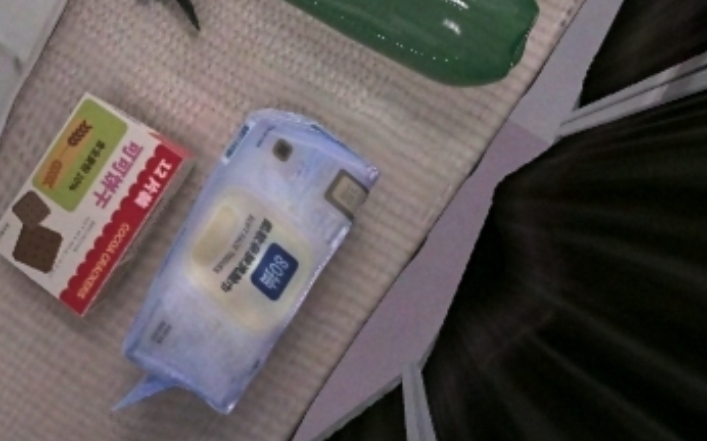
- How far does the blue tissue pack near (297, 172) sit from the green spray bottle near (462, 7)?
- 0.163 m
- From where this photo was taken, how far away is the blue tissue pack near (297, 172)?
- 0.509 m
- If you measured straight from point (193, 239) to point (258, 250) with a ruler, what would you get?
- 0.046 m
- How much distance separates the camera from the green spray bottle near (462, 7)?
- 0.502 m
